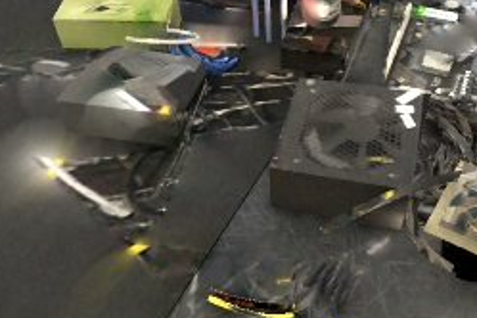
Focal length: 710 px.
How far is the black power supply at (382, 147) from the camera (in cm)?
85.4
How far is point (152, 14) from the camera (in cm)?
102.2
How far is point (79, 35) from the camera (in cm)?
105.0
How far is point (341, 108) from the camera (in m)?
0.856
